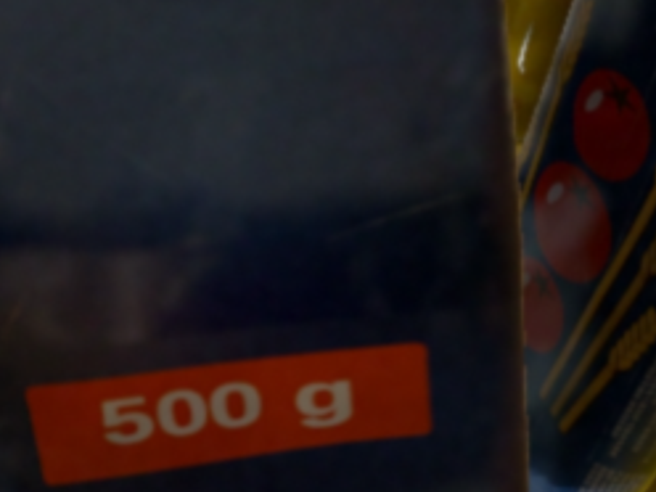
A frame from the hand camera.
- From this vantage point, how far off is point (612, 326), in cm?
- 20.9 cm, roughly.
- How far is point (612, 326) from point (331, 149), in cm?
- Around 12.7 cm, point to point.
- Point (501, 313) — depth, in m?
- 0.109 m, roughly.
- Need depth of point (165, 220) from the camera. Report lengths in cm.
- Roughly 10.1 cm.
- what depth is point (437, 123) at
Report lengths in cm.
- I'd say 10.1 cm.
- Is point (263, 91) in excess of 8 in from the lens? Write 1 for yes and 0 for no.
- 0
